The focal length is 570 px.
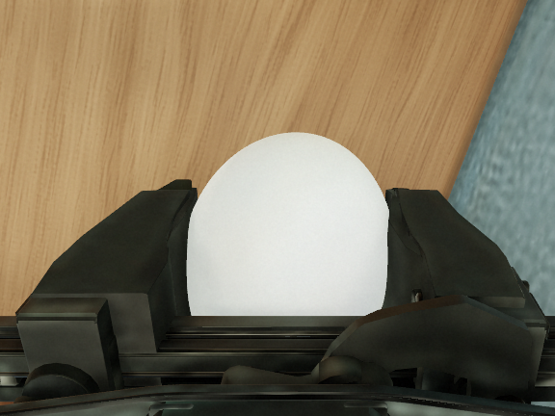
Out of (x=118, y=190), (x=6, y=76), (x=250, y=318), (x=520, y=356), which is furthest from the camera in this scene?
(x=118, y=190)

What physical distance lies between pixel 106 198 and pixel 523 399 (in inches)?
6.50

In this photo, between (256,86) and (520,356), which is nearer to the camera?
(520,356)

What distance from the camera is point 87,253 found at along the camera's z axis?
93 mm

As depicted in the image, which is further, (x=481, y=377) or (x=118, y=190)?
(x=118, y=190)

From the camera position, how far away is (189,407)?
66mm

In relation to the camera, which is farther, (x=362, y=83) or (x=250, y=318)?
(x=362, y=83)

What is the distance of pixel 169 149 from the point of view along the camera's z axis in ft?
0.673

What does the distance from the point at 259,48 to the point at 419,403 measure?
15.4 cm

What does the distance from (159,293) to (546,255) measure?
0.148 m

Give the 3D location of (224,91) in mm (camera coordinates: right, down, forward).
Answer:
(-18, -41, 200)

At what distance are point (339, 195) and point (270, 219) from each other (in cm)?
1.3

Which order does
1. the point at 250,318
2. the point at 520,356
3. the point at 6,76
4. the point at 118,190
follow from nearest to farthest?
the point at 520,356, the point at 250,318, the point at 6,76, the point at 118,190

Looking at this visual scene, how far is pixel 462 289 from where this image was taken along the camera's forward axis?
79 millimetres

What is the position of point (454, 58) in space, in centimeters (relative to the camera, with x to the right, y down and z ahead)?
(6.6, -5.6, 21.1)

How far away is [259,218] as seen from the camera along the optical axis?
100mm

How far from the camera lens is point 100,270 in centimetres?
8.8

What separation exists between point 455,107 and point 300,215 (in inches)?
5.60

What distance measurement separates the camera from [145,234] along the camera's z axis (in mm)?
98

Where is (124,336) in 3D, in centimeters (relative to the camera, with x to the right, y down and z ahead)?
(-2.2, 1.9, 8.5)

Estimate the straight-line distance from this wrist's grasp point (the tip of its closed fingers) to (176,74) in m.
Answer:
0.091

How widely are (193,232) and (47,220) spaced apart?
11.8 cm

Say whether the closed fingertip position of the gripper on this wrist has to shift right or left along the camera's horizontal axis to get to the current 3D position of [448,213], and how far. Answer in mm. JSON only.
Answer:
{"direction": "right", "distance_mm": 29}

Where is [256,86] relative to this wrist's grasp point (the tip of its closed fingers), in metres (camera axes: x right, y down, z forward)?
(-0.010, -0.048, 0.073)

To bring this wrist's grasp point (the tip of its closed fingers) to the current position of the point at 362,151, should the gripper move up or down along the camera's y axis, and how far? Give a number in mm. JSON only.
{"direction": "up", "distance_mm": 27}

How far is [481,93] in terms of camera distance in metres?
0.219

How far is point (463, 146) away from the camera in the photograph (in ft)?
0.749
